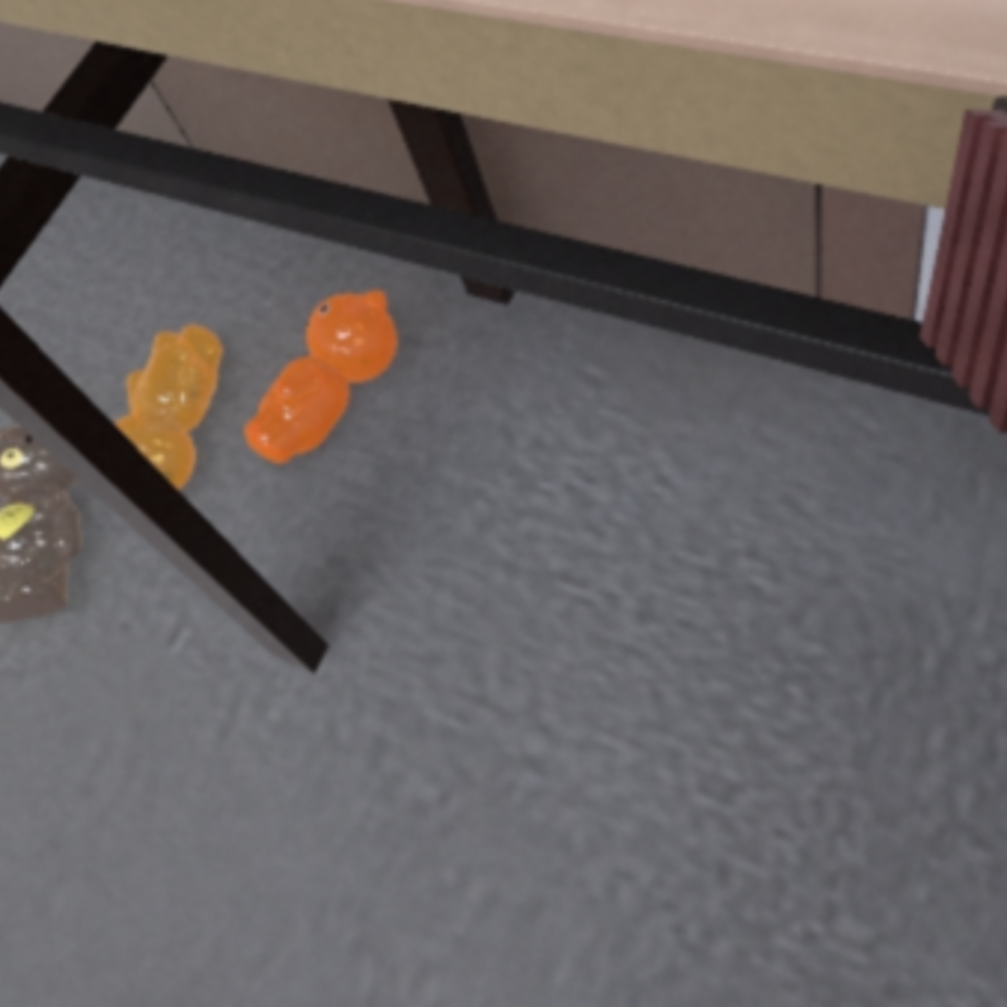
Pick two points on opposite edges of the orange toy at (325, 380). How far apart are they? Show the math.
Actual size ~ 16.6 cm
Edge pixels: (277, 462), (379, 291)
Size in pixels = sqrt((379 - 277)**2 + (462 - 291)**2) = 199 px
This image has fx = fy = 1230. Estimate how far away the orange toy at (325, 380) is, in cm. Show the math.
Distance = focal length * actual size / size in pixels = 1230 * 16.6 / 199 = 102.6 cm
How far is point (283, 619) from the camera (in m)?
0.88
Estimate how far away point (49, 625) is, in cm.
103.3
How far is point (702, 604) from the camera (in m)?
0.90
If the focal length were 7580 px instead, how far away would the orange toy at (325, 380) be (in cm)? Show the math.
Distance = focal length * actual size / size in pixels = 7580 * 16.6 / 199 = 632.3 cm
